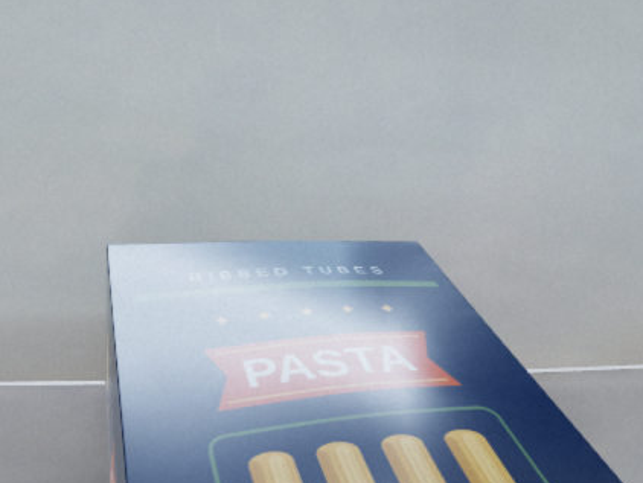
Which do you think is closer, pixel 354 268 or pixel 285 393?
pixel 285 393

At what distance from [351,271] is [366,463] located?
10.0 cm

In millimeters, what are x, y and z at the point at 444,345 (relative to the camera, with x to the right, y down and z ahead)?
(44, 38, 244)

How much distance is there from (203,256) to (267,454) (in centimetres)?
10.3

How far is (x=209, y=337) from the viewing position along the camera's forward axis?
0.742 ft

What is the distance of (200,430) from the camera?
191 mm

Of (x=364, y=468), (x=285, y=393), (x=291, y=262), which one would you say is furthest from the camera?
(x=291, y=262)

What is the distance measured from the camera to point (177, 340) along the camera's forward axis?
0.223m

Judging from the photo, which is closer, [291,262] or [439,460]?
[439,460]

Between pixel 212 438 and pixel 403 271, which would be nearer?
pixel 212 438

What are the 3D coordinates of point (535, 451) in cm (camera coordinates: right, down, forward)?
(6.4, 6.5, 20.7)

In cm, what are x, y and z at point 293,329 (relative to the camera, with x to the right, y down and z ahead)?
(-1.1, 3.2, 23.5)

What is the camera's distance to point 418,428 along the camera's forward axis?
20.4cm

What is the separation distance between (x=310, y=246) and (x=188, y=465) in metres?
0.128

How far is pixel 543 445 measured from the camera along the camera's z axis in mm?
210

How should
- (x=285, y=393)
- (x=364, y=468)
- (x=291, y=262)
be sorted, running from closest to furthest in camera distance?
1. (x=364, y=468)
2. (x=285, y=393)
3. (x=291, y=262)

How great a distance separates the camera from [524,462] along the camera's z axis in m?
0.202

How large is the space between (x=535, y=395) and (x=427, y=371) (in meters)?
0.037

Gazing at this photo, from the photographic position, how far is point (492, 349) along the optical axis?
248mm

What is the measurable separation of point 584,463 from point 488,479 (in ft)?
0.113

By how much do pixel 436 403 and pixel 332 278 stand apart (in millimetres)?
72

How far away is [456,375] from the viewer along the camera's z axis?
0.230 metres

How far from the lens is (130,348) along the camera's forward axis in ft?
0.708
